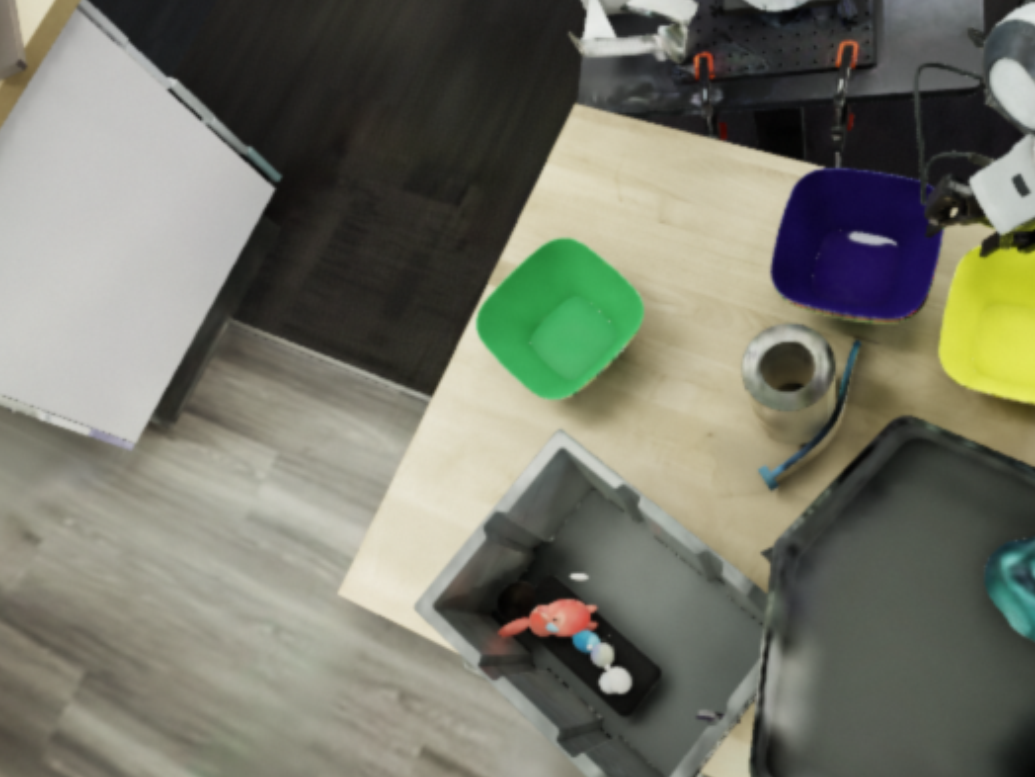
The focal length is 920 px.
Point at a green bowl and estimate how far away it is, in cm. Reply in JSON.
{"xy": [575, 323], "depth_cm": 130.1}
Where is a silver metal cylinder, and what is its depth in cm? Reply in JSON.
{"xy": [796, 418], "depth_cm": 107.1}
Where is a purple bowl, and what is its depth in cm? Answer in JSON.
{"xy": [838, 258], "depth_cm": 122.5}
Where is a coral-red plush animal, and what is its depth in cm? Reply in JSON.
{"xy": [561, 615], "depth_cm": 109.8}
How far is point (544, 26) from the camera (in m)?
2.592
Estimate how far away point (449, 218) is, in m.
2.466
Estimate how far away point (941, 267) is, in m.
1.215
